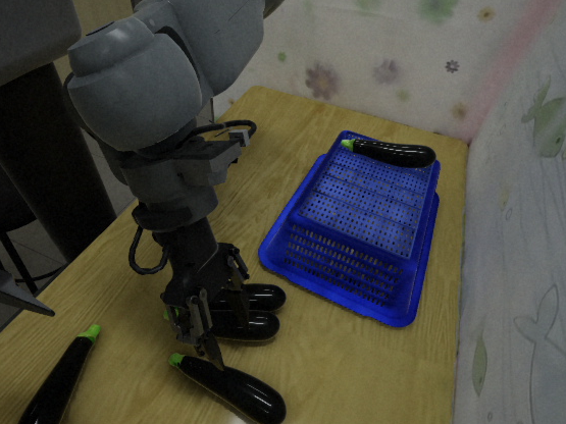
Question: I want to know how far point (72, 329) is from the camera. [inches] A rough figure will do. Number only.
Answer: 19

Question: Next, the distance between point (168, 383) and the blue plastic basket at pixel (415, 270). [inches] A rough figure will do. Number only.
Answer: 14

Question: If I'm looking through this camera, how far away is the blue plastic basket at pixel (415, 270)? [inches] A rough figure will do. Number only.
Answer: 19

Question: what is distance of point (34, 414) to the camera
[inches] A rough figure will do. Number only.
Answer: 14

Question: Depth to point (227, 222), please. [inches] A rough figure will do. Number only.
Answer: 25

